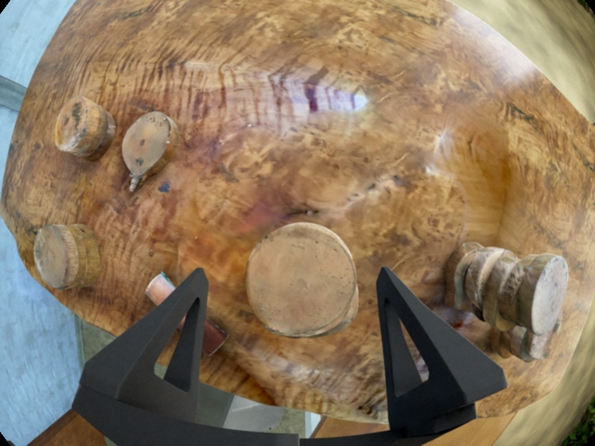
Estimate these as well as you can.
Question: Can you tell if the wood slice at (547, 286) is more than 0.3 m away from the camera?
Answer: No.

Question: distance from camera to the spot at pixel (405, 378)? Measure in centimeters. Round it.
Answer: Approximately 9 cm.

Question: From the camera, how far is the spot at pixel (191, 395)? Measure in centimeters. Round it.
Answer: Close to 9 cm.

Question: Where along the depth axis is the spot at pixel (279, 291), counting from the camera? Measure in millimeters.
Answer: The depth is 155 mm.

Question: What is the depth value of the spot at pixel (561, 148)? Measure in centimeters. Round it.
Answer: Approximately 25 cm.

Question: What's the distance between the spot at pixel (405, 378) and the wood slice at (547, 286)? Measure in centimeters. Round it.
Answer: 17 cm

